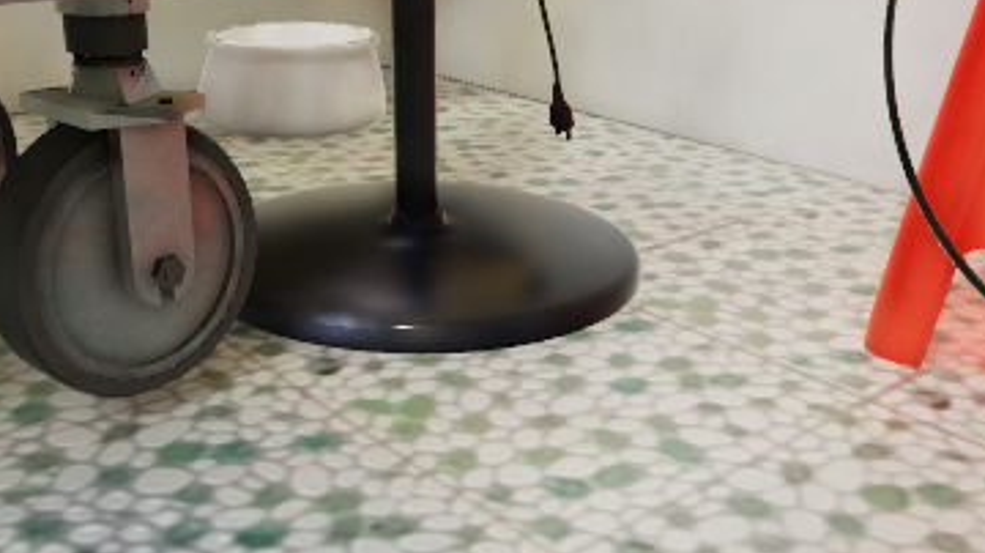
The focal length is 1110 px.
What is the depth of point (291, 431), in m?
0.721
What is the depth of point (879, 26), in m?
1.208
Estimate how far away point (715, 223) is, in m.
1.129
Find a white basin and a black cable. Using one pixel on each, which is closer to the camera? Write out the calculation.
White basin: at (296, 67), depth ≈ 140.8 cm
Black cable: at (565, 121), depth ≈ 99.4 cm
Compare the depths: 99.4 < 140.8
Closer to the camera: black cable
